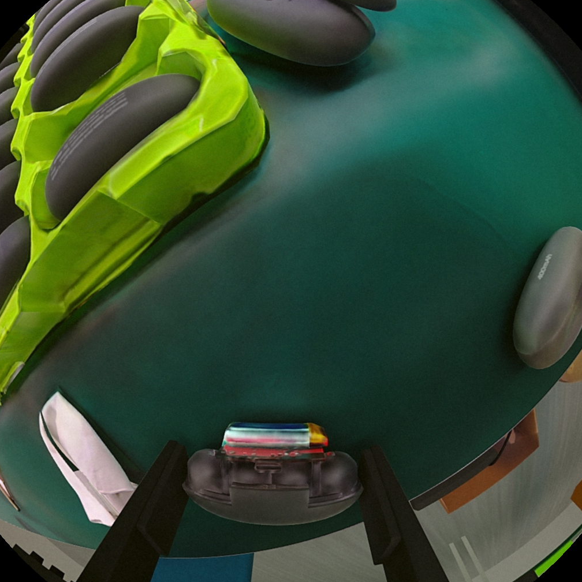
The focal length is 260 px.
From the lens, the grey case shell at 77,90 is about 0.058 m away.
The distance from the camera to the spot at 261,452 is 0.074 m.
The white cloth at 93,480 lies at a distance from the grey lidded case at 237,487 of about 0.095 m.
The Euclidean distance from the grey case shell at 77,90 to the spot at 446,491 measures 0.576 m.
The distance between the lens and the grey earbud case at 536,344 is 0.070 m.
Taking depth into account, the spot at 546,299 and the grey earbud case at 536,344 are 0.018 m apart.
